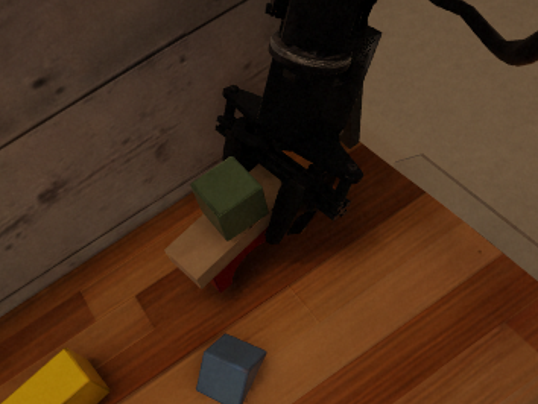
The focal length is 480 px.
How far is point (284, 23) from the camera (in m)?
0.222
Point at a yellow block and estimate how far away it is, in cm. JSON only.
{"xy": [50, 400], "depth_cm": 27.8}
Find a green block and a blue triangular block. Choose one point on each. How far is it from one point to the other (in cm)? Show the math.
Green block: pixel (231, 213), depth ≈ 25.5 cm
Blue triangular block: pixel (234, 374), depth ≈ 27.5 cm
Offset in the image plane ≈ 9.0 cm
Depth offset = 27.5 - 25.5 = 2.0 cm
Distance = √(offset in the image plane² + depth offset²) = √(9.0² + 2.0²) = 9.2 cm
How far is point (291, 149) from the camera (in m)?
0.253
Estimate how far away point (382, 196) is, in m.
0.326
